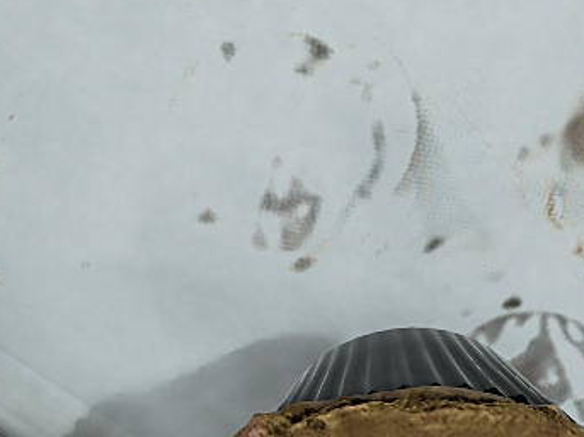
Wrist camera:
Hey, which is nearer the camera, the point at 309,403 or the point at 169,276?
the point at 309,403

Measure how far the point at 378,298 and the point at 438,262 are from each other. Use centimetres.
about 1.6cm

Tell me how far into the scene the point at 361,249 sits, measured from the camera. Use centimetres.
about 22.5cm

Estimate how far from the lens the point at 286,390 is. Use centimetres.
about 24.1cm

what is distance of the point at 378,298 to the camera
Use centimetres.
about 23.0cm

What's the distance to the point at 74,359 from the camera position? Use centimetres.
about 23.8cm

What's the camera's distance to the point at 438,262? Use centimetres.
about 22.6cm

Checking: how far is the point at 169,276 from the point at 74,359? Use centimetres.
about 3.2cm

